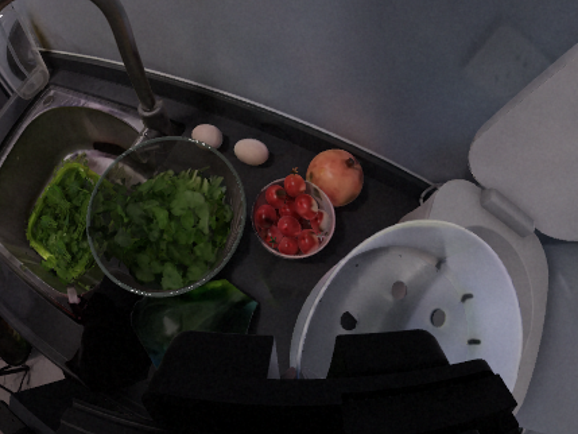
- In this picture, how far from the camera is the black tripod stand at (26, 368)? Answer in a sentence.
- The depth of the black tripod stand at (26, 368) is 0.812 metres.
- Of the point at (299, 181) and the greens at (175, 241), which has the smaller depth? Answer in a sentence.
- Of the greens at (175, 241) and the point at (299, 181), the one nearer the lens is the greens at (175, 241).
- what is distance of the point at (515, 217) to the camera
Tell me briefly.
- The point at (515, 217) sits 0.297 metres from the camera.
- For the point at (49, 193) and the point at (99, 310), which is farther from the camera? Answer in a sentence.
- Comparing the point at (99, 310) and the point at (49, 193), the more distant object is the point at (49, 193).
